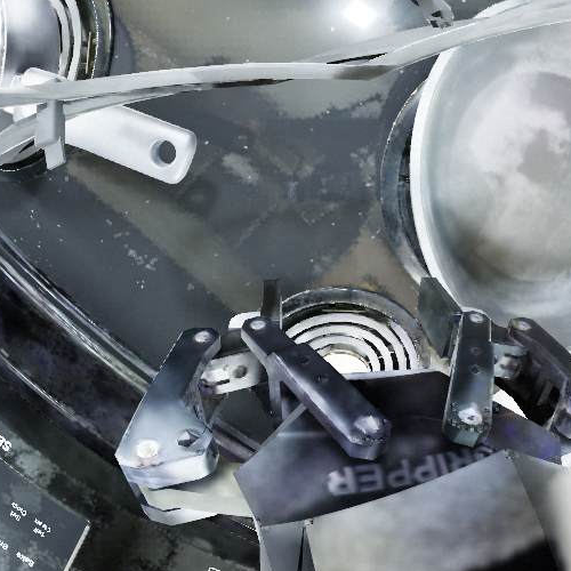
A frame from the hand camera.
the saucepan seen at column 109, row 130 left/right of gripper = left
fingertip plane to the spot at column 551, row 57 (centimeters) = 9.5
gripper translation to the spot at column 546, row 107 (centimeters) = 17.4 to the right, 11.2 up, 9.7 forward
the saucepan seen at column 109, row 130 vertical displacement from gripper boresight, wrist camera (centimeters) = 8.1 up
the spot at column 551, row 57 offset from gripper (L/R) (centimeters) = 17.4 to the right
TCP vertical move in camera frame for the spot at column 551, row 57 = up
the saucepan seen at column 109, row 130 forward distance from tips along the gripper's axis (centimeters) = 3.5
